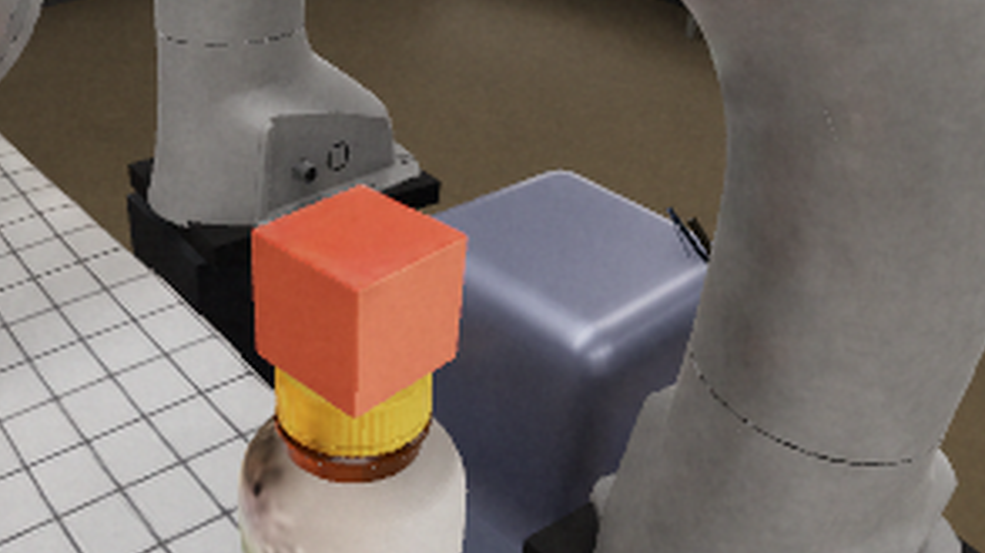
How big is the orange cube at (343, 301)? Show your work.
Real span ≈ 4.8 cm
Edges: (254, 301), (461, 301)
Span in pixels = 461 - 254 = 207 px
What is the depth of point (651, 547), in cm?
38.1
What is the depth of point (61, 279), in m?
0.642
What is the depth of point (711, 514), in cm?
34.5
